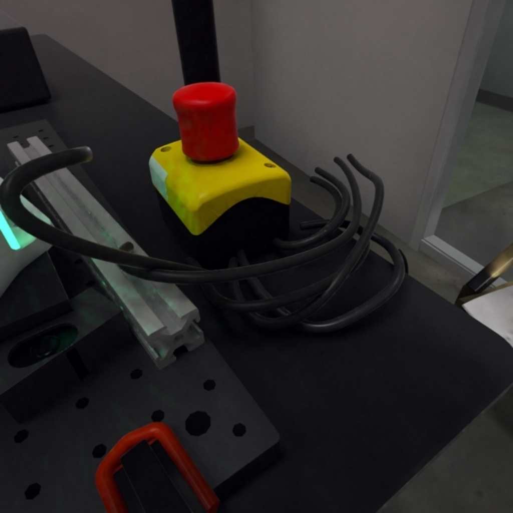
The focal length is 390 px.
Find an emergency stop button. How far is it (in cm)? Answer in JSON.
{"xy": [200, 129], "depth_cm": 22.7}
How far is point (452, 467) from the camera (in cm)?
94.3
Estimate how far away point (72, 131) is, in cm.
46.6
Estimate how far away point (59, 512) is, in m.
0.140
